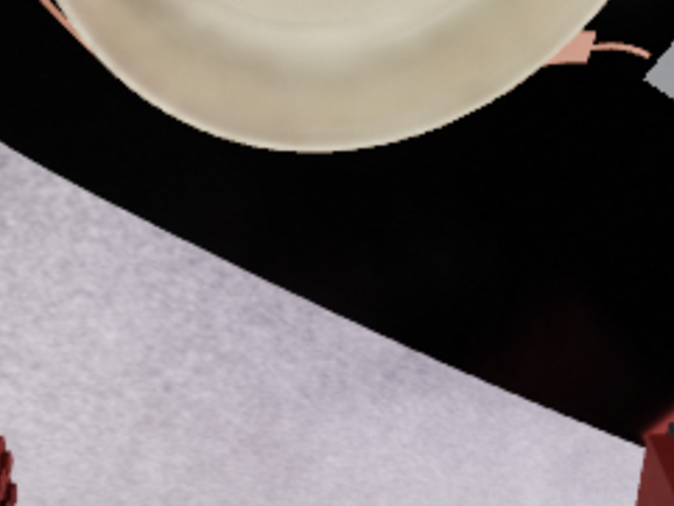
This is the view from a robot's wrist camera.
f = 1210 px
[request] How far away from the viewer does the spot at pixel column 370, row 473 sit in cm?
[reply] approx. 115.0 centimeters
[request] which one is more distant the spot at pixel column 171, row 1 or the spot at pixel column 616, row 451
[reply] the spot at pixel column 616, row 451
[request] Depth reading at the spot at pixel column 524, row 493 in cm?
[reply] approx. 125.1 centimeters
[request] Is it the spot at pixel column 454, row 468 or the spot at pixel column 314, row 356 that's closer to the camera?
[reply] the spot at pixel column 314, row 356
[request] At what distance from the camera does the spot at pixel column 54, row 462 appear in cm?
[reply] approx. 100.4 centimeters
